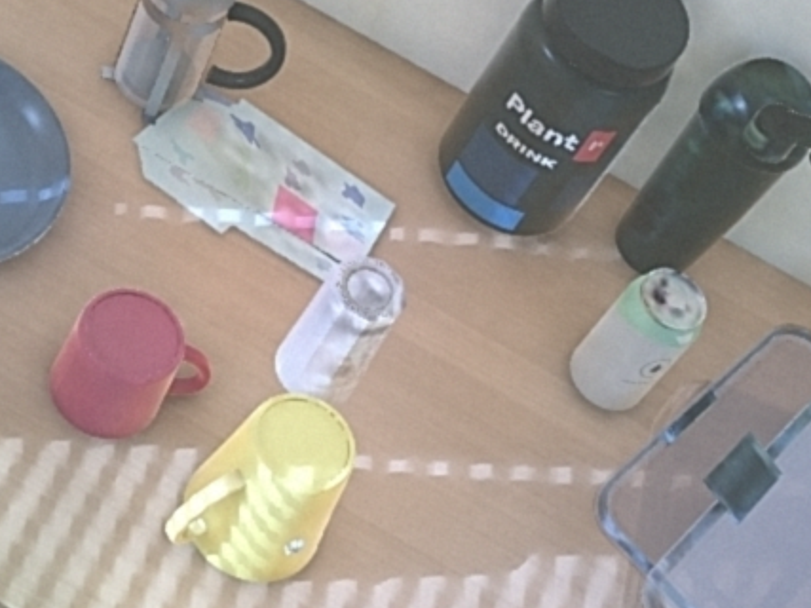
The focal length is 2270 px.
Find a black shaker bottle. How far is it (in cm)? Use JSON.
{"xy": [739, 156], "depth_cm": 174.6}
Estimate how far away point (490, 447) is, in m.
1.763
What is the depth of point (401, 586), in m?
1.673
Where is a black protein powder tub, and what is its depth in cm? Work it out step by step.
Pixel: (534, 139)
Edges: (476, 77), (609, 167)
Size in pixels = √((609 - 476)² + (167 - 77)²) = 161 px
Real size ≈ 12.8 cm
Depth = focal length · real size / size in pixels = 2270 · 12.8 / 161 = 180.5 cm
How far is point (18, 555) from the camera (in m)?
1.596
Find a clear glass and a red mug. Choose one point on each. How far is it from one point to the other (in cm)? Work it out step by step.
Clear glass: pixel (329, 365), depth ≈ 169.2 cm
Red mug: pixel (103, 352), depth ≈ 161.1 cm
Difference in the image plane ≈ 16.6 cm
Depth difference = 169.2 - 161.1 = 8.1 cm
Straight-line distance = √(difference in the image plane² + depth difference²) = √(16.6² + 8.1²) = 18.5 cm
